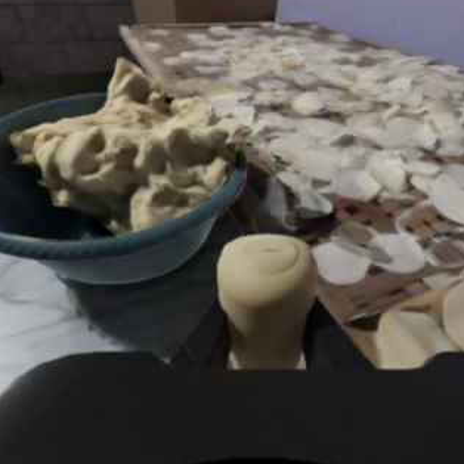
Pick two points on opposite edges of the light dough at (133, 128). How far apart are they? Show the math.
Real size ≈ 14.7 cm
Opposite edges: (92, 214), (157, 81)
Size in the image = √((157 − 92)² + (214 − 81)²) = 148 px
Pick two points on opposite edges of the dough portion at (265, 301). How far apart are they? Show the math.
Real size ≈ 3.2 cm
Opposite edges: (220, 301), (313, 301)
Size in the image = 313 − 220 = 93 px
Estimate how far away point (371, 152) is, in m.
0.38
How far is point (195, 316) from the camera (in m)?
0.27
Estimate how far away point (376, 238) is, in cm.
29.1
